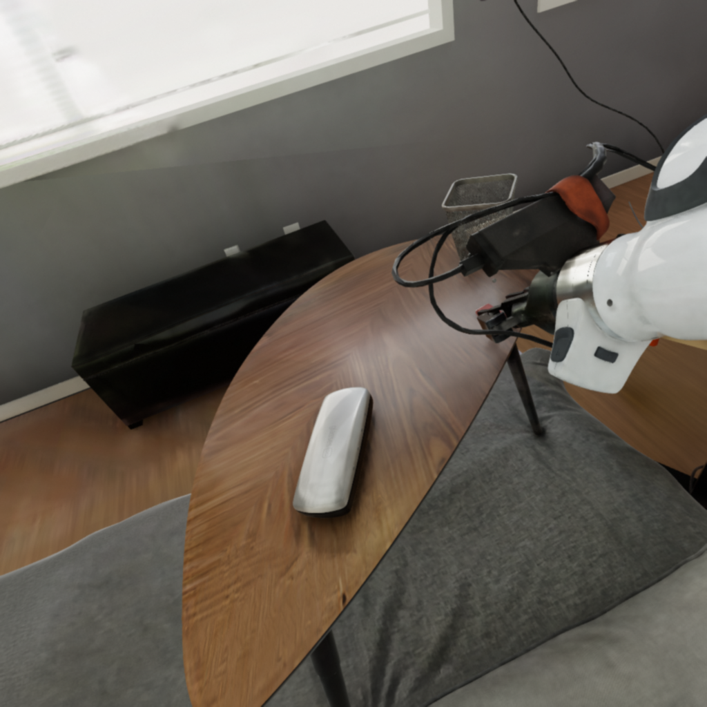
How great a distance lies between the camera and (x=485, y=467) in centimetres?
99.3

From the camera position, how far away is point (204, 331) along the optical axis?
6.188ft

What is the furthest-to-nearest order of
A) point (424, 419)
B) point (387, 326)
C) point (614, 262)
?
point (387, 326) > point (424, 419) > point (614, 262)

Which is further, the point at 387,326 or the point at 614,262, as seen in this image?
the point at 387,326

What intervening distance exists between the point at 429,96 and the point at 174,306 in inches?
59.60

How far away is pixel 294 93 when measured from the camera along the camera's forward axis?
1.892m

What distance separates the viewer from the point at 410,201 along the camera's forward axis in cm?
236.9

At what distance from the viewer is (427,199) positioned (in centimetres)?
239.6

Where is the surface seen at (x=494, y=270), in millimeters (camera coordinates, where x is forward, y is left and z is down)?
(392, -123, -73)

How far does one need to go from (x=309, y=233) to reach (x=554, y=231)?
186.0 cm

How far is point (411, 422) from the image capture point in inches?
20.38

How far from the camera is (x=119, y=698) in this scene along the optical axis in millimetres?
815

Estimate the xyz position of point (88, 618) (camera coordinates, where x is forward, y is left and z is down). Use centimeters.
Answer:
(92.5, 54.7, 54.7)

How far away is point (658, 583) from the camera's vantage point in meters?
0.653

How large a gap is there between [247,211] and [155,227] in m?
0.414

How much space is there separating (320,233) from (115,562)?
157.0 cm

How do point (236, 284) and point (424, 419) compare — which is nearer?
point (424, 419)
